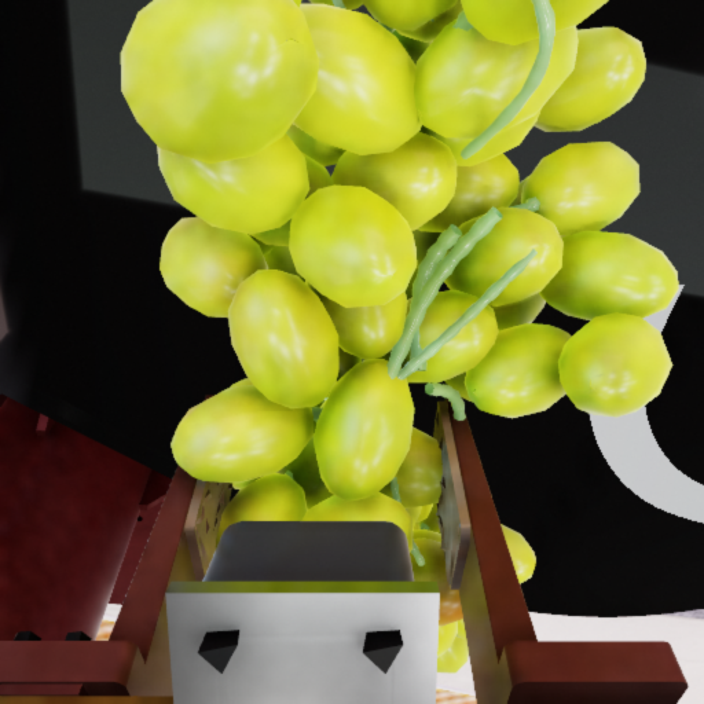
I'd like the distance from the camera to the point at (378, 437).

0.118 m

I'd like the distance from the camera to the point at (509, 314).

0.146 m

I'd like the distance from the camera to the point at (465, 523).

0.117 m

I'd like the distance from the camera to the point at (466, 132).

0.099 m

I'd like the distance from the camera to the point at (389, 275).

0.095 m

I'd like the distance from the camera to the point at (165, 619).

0.105 m

